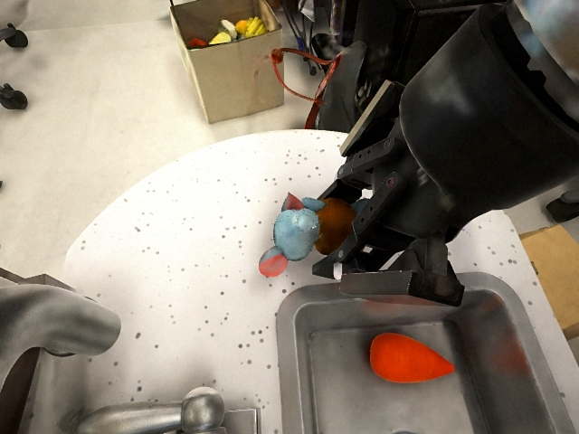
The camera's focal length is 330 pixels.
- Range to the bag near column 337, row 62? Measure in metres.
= 0.771
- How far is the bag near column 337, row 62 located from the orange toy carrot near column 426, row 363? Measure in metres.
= 0.692
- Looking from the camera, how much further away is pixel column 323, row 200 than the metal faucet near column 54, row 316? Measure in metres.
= 0.156
